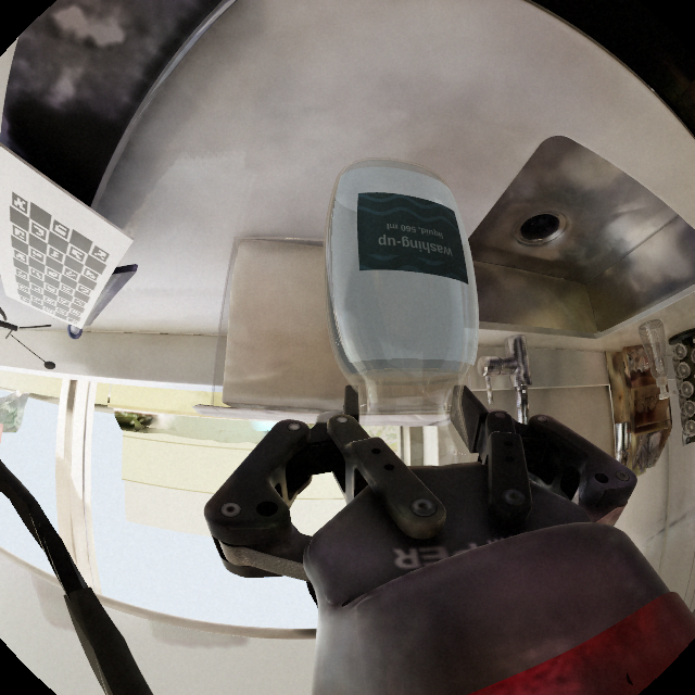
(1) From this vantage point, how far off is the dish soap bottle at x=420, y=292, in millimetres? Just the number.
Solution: 144
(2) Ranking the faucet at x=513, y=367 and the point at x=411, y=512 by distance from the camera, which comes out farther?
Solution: faucet at x=513, y=367
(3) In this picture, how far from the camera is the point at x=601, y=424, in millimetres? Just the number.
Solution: 696
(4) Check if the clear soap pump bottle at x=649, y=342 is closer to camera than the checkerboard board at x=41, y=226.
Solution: No.
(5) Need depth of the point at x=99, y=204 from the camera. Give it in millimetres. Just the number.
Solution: 218
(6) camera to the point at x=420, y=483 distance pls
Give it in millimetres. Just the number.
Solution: 76
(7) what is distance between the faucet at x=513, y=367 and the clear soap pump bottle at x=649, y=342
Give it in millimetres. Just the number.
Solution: 381
